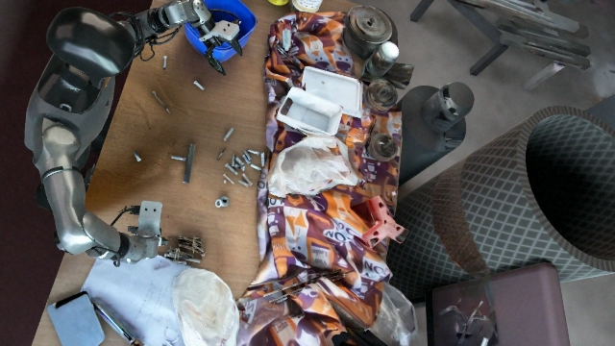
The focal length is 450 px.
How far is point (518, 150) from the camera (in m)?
1.254
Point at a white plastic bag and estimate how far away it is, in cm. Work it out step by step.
Pixel: (196, 305)
Opposite edges: (174, 307), (237, 307)
Size in the image = 237 - 174 = 63 px
True size: about 15.6 cm
Distance = focal length * true size / size in the image = 450 * 15.6 / 63 = 111.4 cm
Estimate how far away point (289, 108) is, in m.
1.456
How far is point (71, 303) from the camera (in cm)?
106.5
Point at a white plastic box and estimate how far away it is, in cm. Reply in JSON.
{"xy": [314, 116], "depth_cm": 147.4}
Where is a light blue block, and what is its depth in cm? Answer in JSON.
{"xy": [76, 310], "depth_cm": 106.2}
